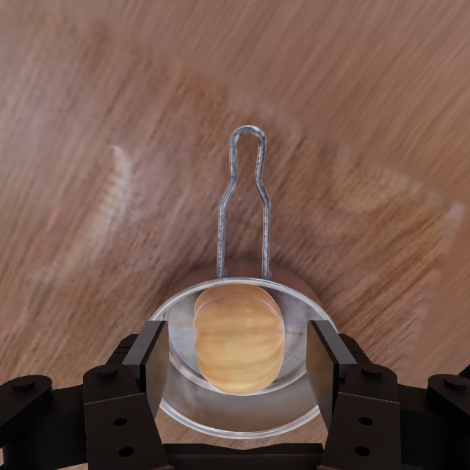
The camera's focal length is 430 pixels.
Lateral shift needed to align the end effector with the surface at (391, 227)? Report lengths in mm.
right by 75 millimeters
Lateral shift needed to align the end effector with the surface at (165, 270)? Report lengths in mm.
left by 36 millimeters
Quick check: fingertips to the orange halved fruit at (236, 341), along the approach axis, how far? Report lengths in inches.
about 1.9 inches
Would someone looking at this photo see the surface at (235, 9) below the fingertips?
no
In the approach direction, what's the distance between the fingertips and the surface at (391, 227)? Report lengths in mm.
about 62 millimeters
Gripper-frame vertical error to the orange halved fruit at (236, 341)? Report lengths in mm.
down by 16 millimeters
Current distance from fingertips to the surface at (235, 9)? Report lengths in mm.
about 130 millimeters
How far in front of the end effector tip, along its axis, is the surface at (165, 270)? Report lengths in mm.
about 73 millimeters
